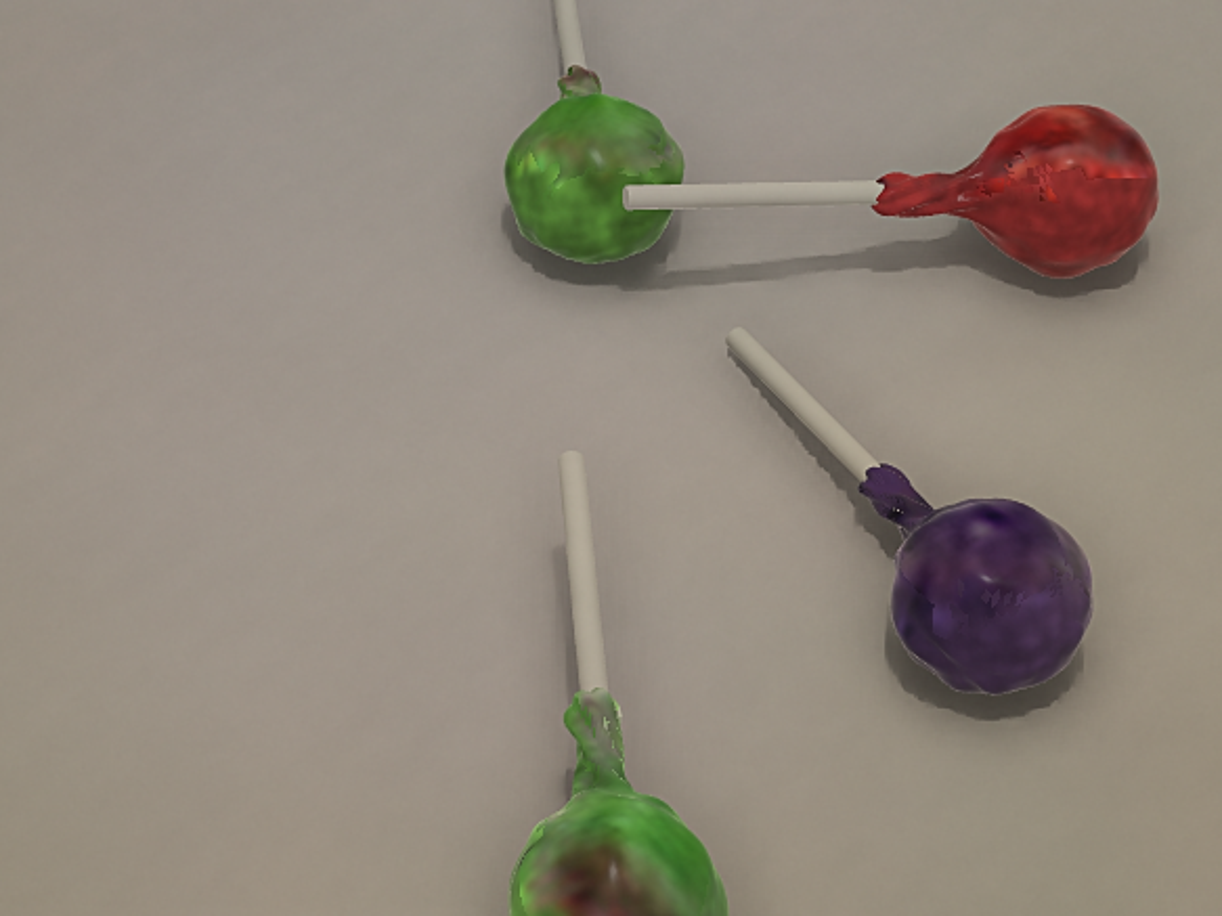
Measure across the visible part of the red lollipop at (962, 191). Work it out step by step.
Real span ≈ 8.2 cm
Endpoints: (622, 191), (1158, 191)
Span in the image = 1158 - 622 = 536 px
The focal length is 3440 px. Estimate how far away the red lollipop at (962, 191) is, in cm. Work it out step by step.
Distance = focal length * real span / span in the image = 3440 * 8.2 / 536 = 52.6 cm
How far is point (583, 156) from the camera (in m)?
0.51
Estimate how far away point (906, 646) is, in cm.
45.8
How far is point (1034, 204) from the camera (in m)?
0.52
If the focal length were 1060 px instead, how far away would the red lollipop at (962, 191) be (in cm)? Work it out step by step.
Distance = focal length * real span / span in the image = 1060 * 8.2 / 536 = 16.2 cm
